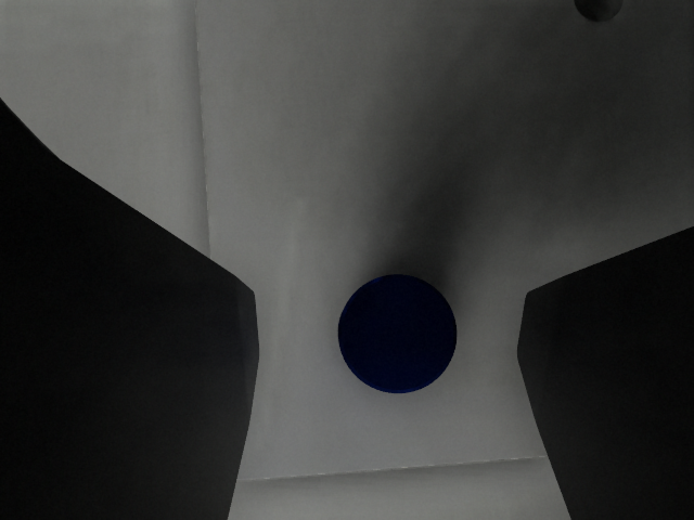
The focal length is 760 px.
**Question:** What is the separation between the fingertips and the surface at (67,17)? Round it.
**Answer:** About 10 cm.

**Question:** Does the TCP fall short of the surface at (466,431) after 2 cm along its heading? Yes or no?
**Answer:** No.

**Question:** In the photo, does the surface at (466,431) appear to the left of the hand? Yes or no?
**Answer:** No.

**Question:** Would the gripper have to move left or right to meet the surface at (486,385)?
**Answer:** Right.

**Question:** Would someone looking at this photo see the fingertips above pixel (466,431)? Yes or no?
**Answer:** Yes.

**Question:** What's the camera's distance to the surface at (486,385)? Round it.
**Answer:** About 13 cm.

